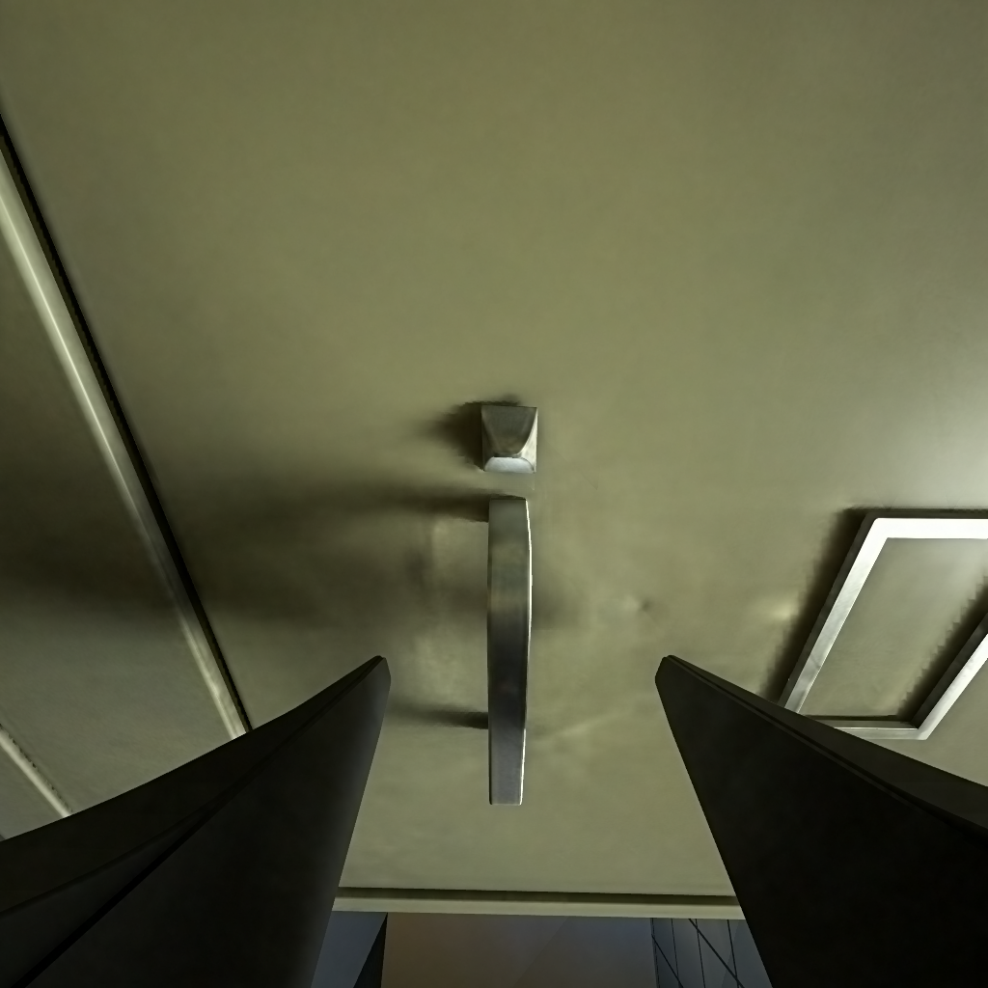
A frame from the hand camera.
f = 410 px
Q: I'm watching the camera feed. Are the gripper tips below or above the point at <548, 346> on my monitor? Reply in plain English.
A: The gripper tips appear below the point at <548, 346> in the image.
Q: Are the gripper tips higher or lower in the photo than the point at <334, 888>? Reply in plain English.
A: In the photo, the gripper tips appear higher than the point at <334, 888>.
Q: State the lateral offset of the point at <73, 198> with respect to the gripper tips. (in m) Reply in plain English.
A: It's 0.089 m left.
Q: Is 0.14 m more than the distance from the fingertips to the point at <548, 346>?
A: Yes
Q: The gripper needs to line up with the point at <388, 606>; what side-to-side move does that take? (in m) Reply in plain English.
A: Approximately 0.040 m left.
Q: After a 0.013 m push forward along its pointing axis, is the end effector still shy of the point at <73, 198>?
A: Yes
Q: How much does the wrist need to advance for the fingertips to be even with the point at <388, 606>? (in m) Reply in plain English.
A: 0.016 m from the fingertips.
